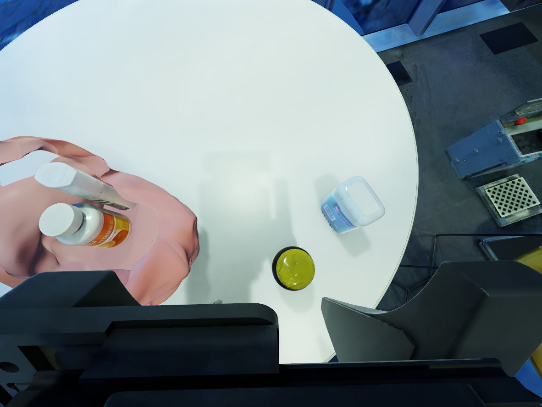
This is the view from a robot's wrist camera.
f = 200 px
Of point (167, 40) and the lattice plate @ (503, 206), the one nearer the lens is point (167, 40).
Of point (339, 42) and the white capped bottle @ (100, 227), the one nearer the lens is the white capped bottle @ (100, 227).
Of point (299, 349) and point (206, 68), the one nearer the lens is point (299, 349).
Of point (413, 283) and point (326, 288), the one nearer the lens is point (326, 288).
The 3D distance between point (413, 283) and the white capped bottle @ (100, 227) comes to 162 cm.
